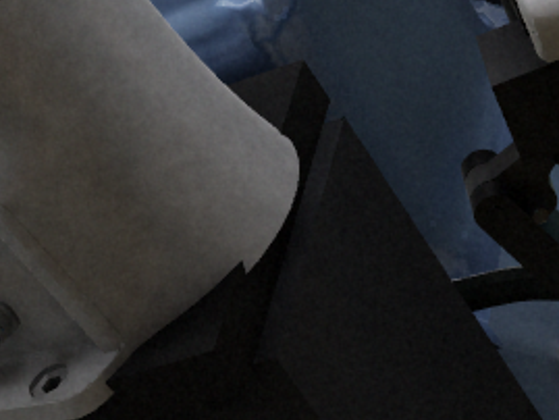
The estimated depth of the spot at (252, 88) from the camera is 47.0 inches.
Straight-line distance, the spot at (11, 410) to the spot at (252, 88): 6.9 inches.
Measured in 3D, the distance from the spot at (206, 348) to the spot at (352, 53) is 10.3 inches.
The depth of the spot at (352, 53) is 50.9 inches.
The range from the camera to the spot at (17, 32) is 41.2 inches.
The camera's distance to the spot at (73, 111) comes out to 41.9 inches.
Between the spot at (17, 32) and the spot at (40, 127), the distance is 1.4 inches.
